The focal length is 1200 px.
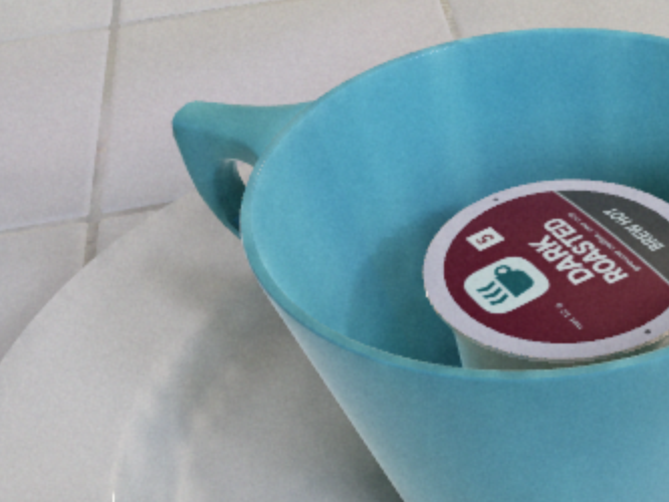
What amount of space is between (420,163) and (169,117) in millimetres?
151

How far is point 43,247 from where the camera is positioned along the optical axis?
0.328m

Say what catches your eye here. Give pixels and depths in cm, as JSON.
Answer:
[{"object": "blue cup", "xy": [651, 458], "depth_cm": 17.8}]

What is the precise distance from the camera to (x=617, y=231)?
8.07 inches

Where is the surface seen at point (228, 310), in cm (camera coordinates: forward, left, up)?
(27.2, 2.3, -1.3)

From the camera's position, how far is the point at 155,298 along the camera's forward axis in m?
0.271

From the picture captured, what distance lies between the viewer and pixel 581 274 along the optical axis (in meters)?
0.197

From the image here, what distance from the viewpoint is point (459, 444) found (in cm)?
17.6

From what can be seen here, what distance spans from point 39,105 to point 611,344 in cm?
25.1

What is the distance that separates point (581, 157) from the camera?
0.785 feet

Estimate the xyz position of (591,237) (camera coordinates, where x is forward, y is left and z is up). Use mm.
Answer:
(204, -45, 2)

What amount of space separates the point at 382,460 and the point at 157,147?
17.8 cm

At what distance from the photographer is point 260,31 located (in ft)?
1.340

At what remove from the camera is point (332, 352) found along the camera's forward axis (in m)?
0.174

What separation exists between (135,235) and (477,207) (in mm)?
97
